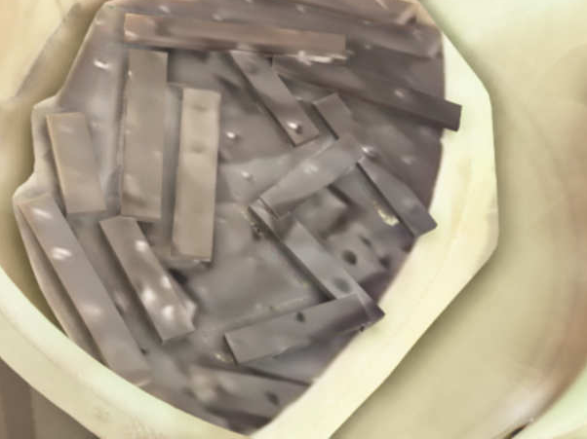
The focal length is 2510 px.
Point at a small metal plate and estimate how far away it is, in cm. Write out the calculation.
Position in the image: (336, 281)
Edges: (257, 199), (374, 323)
Size in the image = sqrt((374 - 257)^2 + (323 - 199)^2) = 170 px
Physical size: about 8.1 cm
Distance from the camera = focal length * physical size / size in the image = 2510 * 8.1 / 170 = 119.6 cm
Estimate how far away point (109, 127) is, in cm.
118.7
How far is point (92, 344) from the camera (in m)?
1.11
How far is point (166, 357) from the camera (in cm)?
111.6
